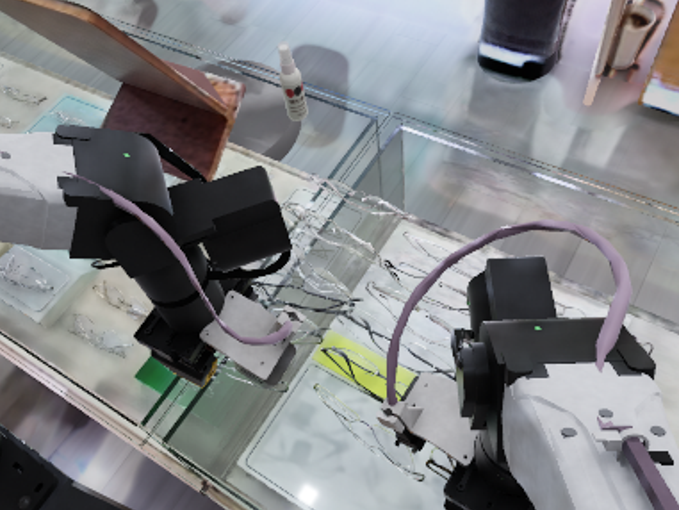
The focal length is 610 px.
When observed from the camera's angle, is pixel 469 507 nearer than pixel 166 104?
Yes

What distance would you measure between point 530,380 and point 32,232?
29.6cm

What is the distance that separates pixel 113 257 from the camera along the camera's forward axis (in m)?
0.403

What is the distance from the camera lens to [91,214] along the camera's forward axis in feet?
1.204

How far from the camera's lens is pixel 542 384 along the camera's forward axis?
10.31 inches

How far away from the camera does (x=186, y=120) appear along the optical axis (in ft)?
2.882

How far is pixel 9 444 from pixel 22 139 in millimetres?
401

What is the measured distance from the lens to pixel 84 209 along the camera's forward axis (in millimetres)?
362

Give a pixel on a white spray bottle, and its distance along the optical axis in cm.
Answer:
(294, 95), 82.3 cm

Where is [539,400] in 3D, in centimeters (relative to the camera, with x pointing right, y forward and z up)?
(8.4, 25.4, -6.1)

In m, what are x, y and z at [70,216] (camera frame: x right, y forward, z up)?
(-0.163, 0.362, 0.023)

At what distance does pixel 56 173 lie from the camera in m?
0.358

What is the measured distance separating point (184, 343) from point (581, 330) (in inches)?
13.29

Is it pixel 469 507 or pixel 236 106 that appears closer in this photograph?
pixel 469 507

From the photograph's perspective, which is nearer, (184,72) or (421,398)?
(421,398)

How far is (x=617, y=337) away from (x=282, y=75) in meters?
0.619

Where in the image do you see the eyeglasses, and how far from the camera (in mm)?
[403, 457], 571 mm

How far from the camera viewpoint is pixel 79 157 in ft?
1.227

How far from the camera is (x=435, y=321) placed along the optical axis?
65.7 cm

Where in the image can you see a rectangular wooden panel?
(152, 104)
